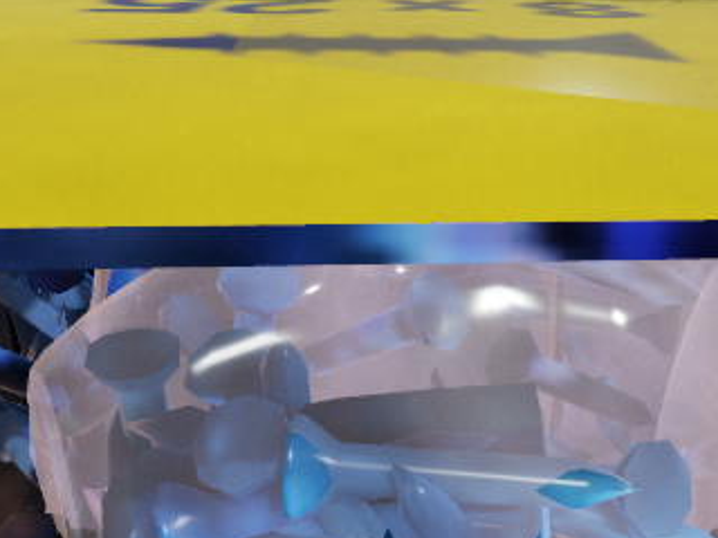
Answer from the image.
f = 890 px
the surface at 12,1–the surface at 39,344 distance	0.05 m.
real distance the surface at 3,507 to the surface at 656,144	0.13 m.
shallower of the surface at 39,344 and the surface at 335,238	The surface at 335,238.
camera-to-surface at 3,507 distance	0.15 m.
